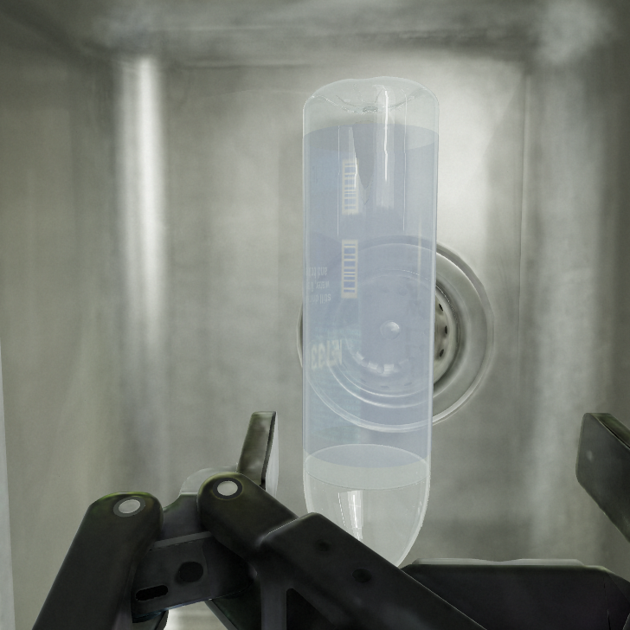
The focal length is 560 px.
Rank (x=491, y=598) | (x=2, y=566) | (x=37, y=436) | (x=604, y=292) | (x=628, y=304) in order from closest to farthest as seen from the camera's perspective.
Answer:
1. (x=491, y=598)
2. (x=2, y=566)
3. (x=37, y=436)
4. (x=628, y=304)
5. (x=604, y=292)

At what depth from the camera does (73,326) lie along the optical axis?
0.289 m

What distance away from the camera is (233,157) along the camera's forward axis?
0.332m

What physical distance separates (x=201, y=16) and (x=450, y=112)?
0.503 ft

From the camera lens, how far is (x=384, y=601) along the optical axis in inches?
3.09

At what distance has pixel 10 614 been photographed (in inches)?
8.35

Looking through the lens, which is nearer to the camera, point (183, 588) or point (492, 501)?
point (183, 588)

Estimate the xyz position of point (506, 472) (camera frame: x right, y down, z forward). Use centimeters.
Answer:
(11.9, 9.8, 34.7)

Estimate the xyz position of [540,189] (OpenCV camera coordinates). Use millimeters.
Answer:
(133, -74, 328)

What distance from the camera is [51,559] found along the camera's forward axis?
0.266 meters

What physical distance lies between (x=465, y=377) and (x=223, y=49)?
9.57 inches

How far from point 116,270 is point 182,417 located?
98 millimetres

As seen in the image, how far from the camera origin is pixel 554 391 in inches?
13.18

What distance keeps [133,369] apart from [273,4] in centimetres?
22.5

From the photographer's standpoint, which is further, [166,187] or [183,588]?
[166,187]

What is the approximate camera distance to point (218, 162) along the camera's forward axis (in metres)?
0.333

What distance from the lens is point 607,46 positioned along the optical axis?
0.299 metres
